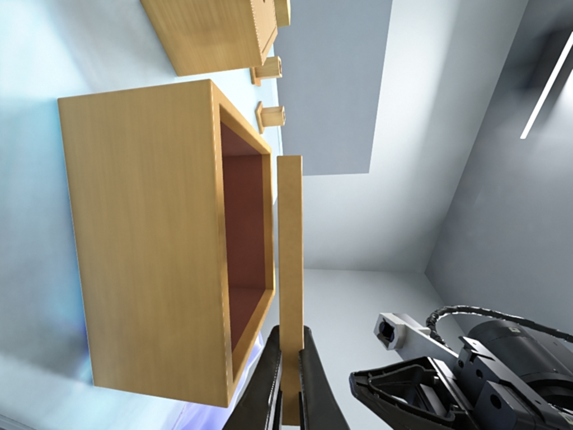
Find the distance between the wooden box at column 146, row 186 and the camera. It's about 91 mm away.
Let me know the depth of point column 235, row 58. 163 mm.
How far does point column 125, row 303 lie from the point of view of this shot? Its depth is about 100 mm.
Okay, point column 209, row 136 versus point column 374, row 395: which one's closer to the camera? Point column 209, row 136.
Tell me the distance from the camera to point column 258, row 249. 203 mm.
In the actual world, the wooden box at column 146, row 186 is how far from point column 258, row 425? I'd say 100 mm.
distance from camera to point column 83, row 302? 104 mm, roughly.
